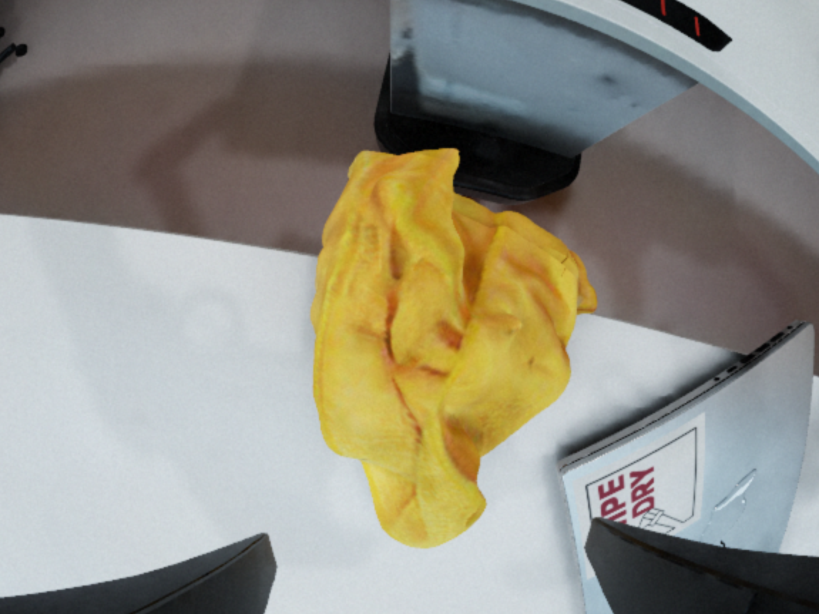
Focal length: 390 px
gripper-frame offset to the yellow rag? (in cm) Left by 0.2 cm; up by 5.8 cm; forward by 3.7 cm
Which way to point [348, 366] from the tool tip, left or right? Left
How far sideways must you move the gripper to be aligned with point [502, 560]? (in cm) Right by 5.4 cm
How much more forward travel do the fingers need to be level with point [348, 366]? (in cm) 4.4 cm
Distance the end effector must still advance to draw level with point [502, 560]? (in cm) 10.4 cm
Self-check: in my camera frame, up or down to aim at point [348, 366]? Up
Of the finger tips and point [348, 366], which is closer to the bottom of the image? The finger tips
